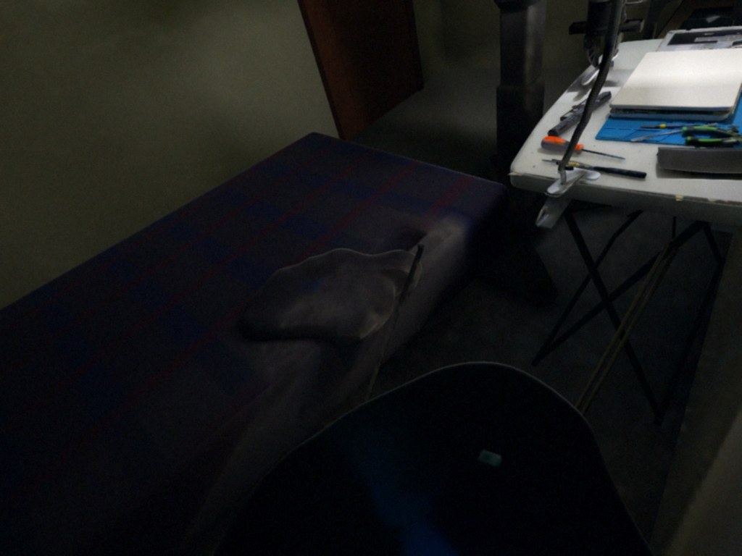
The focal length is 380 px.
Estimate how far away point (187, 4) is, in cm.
183.6
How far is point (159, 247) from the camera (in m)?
1.36
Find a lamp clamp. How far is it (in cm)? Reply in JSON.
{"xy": [552, 208], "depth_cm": 72.1}
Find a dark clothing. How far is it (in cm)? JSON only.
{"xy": [307, 290], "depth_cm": 91.7}
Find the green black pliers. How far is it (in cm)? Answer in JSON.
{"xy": [732, 133], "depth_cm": 65.8}
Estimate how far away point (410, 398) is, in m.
0.69
